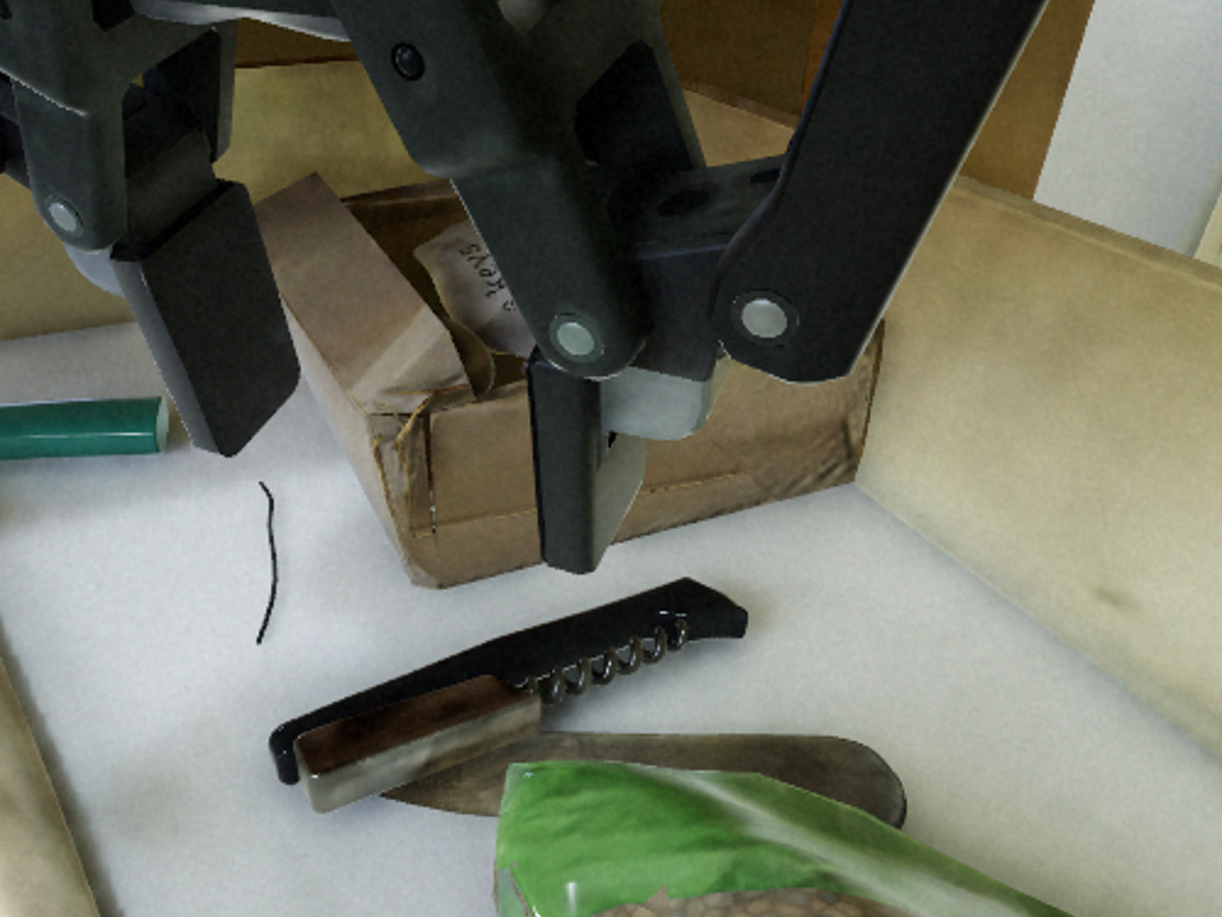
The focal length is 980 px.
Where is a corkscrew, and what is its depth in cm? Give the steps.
Location: (443, 698)
Opposite edges: (279, 779), (731, 599)
Span in pixels = sqrt((731 - 279)**2 + (779 - 599)**2) = 487 px
True span ~ 11.5 cm
Distance from the camera = focal length * true span / span in pixels = 980 * 11.5 / 487 = 23.1 cm
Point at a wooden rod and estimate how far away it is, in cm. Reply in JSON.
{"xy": [30, 910], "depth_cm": 16.8}
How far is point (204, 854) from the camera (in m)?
0.194
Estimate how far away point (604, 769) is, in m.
0.155
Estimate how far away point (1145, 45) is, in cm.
145.7
